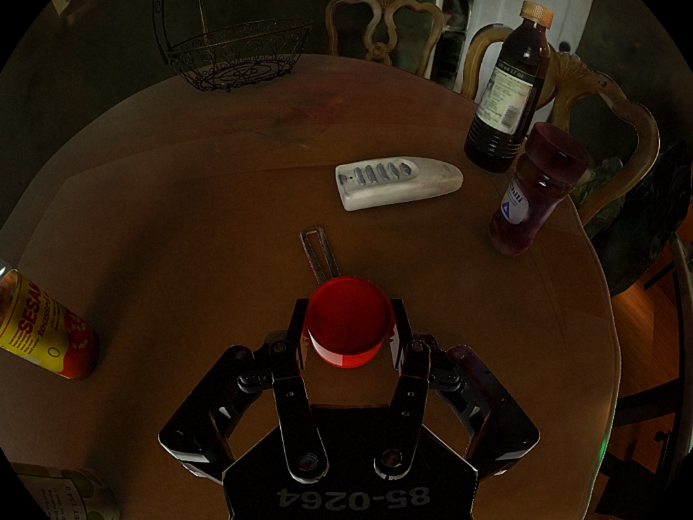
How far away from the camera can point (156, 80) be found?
92.9 cm

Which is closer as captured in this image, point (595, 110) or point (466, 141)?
point (466, 141)

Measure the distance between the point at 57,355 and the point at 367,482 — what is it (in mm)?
223

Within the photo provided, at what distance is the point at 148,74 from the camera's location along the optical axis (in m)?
0.869

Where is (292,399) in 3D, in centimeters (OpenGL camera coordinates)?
(-1.9, -4.8, -8.5)

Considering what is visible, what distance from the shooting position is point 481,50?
442 millimetres

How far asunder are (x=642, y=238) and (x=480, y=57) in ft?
2.845

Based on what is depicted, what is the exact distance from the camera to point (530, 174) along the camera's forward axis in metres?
0.151

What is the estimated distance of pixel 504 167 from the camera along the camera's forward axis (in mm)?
276

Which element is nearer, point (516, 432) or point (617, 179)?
point (516, 432)

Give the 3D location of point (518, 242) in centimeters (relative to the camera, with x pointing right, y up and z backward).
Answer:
(14.7, 1.5, -19.9)

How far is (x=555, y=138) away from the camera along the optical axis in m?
0.133

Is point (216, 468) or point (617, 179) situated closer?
point (216, 468)

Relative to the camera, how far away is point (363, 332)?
5.75 inches

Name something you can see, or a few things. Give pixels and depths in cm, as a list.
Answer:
- wooden chair (559,81): 33.2 cm
- white remote control (358,187): 23.2 cm
- small dark jar (511,219): 19.1 cm
- red round container (348,328): 14.7 cm
- dark sauce bottle (509,78): 19.5 cm

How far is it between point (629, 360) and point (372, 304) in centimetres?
172.9

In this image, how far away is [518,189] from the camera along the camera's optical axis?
0.170 meters

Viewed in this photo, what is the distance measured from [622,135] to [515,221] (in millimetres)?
1819
